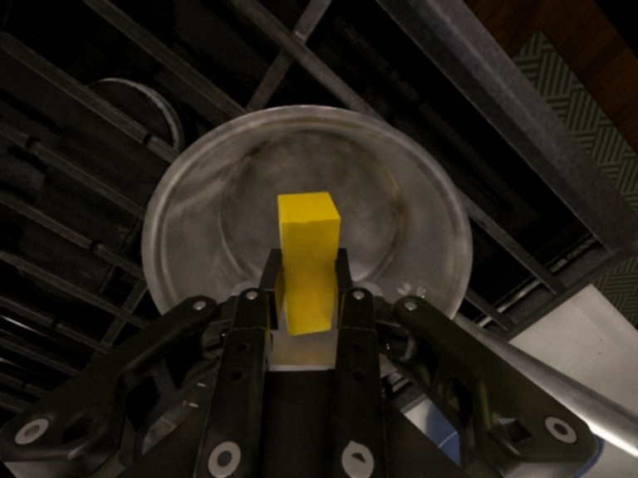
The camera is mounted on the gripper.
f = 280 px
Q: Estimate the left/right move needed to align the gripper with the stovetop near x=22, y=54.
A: Left 6.7 inches.
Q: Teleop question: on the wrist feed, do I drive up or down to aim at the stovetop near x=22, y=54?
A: Up.
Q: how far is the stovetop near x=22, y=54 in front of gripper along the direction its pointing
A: Approximately 2.5 inches.
